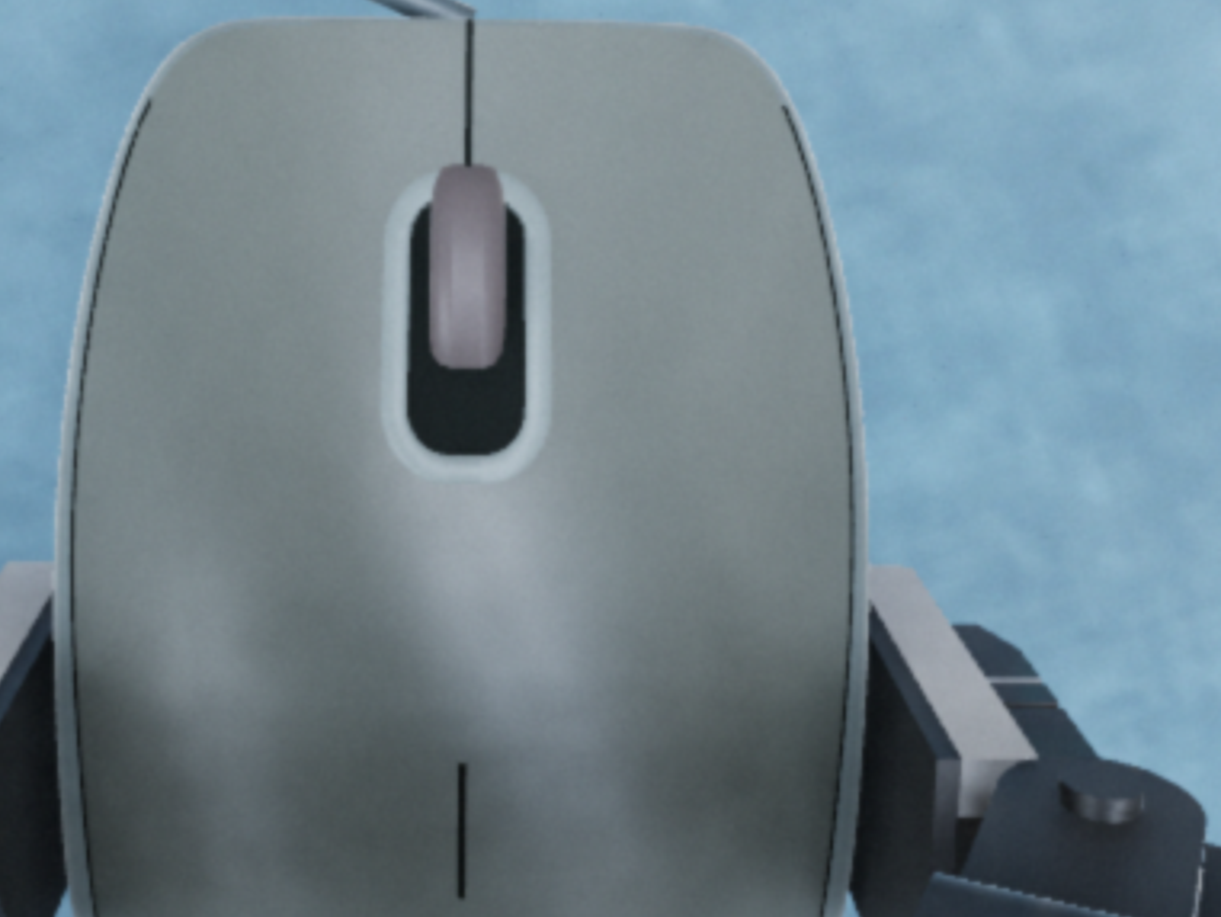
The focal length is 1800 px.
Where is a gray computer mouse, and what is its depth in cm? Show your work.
Pixel: (539, 710)
Opposite edges: (54, 559), (867, 559)
Size in pixels = 867 - 54 = 813 px
True size: about 5.8 cm
Depth = focal length * true size / size in pixels = 1800 * 5.8 / 813 = 12.8 cm
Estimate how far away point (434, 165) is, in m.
0.129
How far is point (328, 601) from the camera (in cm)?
12.1
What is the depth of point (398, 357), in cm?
12.4
